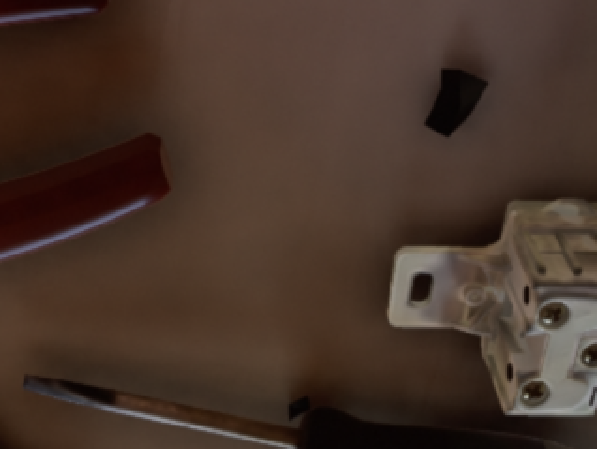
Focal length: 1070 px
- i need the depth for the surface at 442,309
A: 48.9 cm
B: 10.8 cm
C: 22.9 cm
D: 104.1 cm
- C
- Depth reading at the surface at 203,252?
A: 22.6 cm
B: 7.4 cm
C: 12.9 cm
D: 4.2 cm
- A
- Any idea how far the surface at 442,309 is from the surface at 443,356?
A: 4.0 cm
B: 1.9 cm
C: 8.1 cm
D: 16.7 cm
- B
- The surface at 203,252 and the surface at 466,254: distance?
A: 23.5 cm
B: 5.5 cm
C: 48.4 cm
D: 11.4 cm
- B
